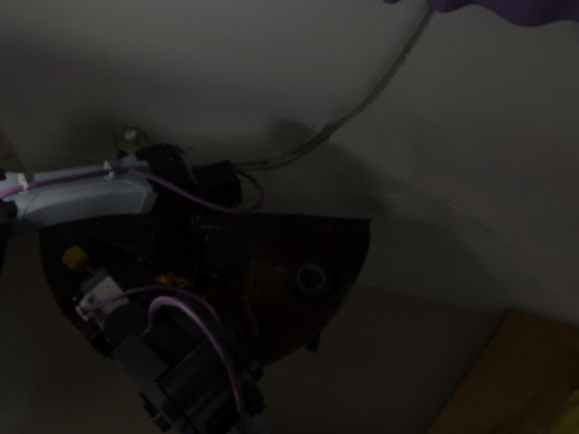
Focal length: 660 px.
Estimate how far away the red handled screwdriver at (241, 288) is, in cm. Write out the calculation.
Real span ≈ 15.4 cm
Opposite edges: (230, 248), (256, 338)
Span in pixels = √((256 − 230)² + (338 − 248)²) = 94 px
Depth = focal length × real span ÷ span in pixels = 660 × 15.4 ÷ 94 = 108.1 cm
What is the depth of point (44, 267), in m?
1.069
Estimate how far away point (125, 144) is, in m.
1.293
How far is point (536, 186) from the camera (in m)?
1.175
